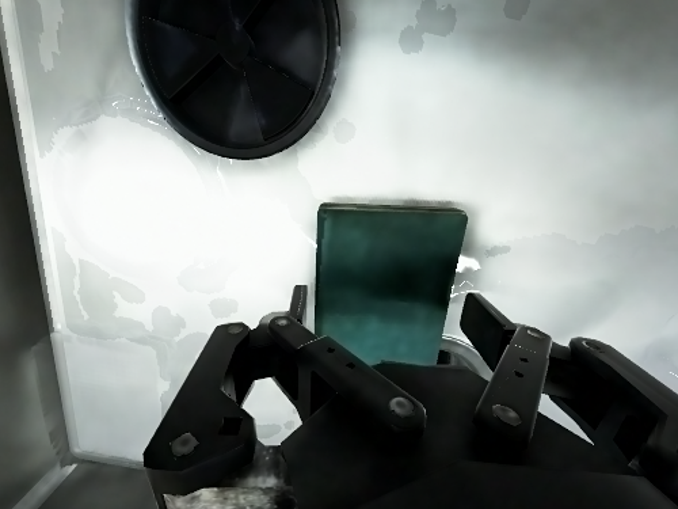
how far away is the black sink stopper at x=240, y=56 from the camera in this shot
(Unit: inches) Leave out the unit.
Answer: 4.9
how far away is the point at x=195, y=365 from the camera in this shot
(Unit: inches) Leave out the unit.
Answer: 3.2
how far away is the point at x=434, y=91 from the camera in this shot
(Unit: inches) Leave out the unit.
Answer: 5.7
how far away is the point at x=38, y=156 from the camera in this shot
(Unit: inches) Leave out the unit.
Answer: 5.7
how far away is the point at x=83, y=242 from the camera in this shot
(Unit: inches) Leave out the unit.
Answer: 6.2
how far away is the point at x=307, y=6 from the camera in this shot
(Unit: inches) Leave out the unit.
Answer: 5.1
